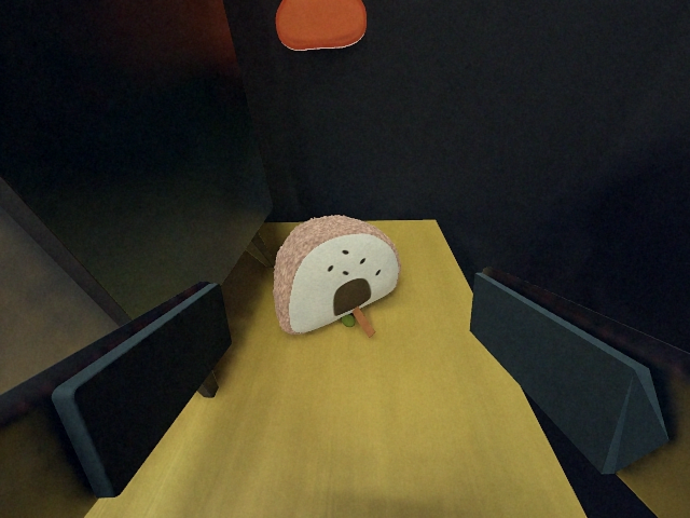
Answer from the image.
From the viewpoint of this shot, is the point at (288,387) under 80 cm away? True or false?
=> True.
From the camera, how far is the point at (326,253)? (Unit: centimeters) Leave out the unit.
=> 33.9
Range to the point at (70,188)? (Unit: centimeters) Leave out the unit.
=> 14.4
Estimate depth: the point at (375,423). (Unit: centimeters) Leave out the unit.
=> 27.3
Estimate the distance between the camera and the pink plush toy near (320,287). (Unit: centimeters) Leave out the unit.
=> 34.3
Find the distance between the pink plush toy near (320,287) and the point at (433,444). (Unit: centimeters) Leave out the unit.
=> 22.0
Say the depth of the point at (433,444). (Unit: centimeters) Leave out the unit.
=> 25.6
In this picture, how far from the camera is the point at (299,263)? (Unit: centimeters) Leave out the unit.
=> 33.4
